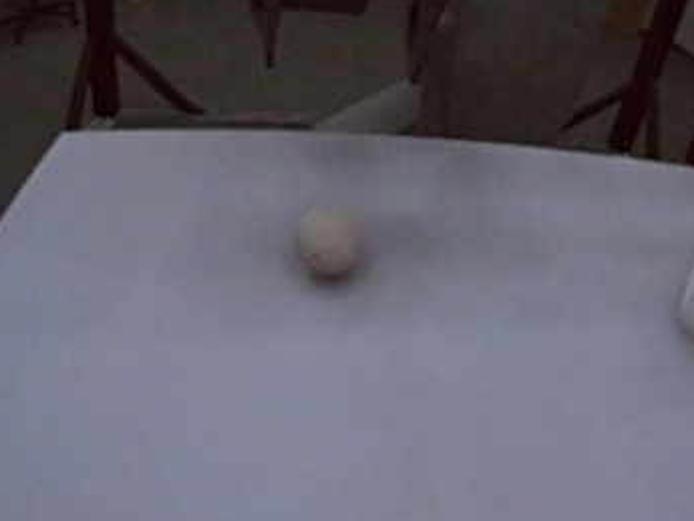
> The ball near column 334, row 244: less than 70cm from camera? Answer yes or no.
yes
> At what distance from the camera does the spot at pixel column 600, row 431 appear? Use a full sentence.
From the viewpoint of this photo, the spot at pixel column 600, row 431 is 24.3cm away.
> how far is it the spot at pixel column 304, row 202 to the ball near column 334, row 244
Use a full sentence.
Taking depth into account, the spot at pixel column 304, row 202 and the ball near column 334, row 244 are 9.3cm apart.
